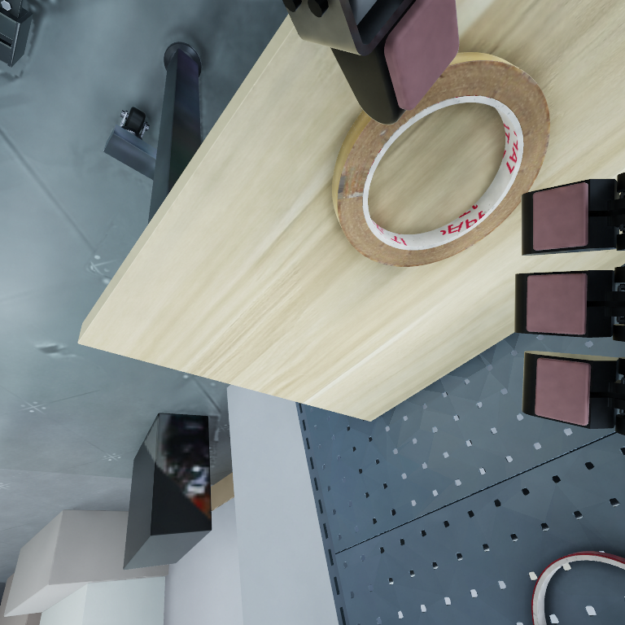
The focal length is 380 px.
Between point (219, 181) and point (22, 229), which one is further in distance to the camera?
point (22, 229)

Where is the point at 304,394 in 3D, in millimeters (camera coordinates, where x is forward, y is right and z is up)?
(343, -7, -74)

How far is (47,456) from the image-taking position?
155.7 centimetres

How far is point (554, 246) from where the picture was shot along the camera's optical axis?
0.151m

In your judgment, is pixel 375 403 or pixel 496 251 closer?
pixel 496 251

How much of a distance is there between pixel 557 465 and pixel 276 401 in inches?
38.88

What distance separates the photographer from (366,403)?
1.254 ft

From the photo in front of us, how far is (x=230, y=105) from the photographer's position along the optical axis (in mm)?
165

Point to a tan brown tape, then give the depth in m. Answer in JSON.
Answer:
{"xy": [482, 72], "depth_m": 0.154}

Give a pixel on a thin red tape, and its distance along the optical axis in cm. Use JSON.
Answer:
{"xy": [537, 604], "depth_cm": 25.4}

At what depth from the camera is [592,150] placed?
0.685 feet

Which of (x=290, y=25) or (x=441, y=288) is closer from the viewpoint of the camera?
(x=290, y=25)

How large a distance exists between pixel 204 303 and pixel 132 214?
0.735 meters

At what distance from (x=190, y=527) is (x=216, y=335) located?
128.0cm

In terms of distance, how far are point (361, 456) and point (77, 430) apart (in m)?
1.435

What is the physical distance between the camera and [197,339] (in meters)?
0.258

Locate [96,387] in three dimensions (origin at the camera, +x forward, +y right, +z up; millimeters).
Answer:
(1287, -729, -254)

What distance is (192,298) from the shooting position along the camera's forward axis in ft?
0.751

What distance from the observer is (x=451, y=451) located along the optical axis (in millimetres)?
350
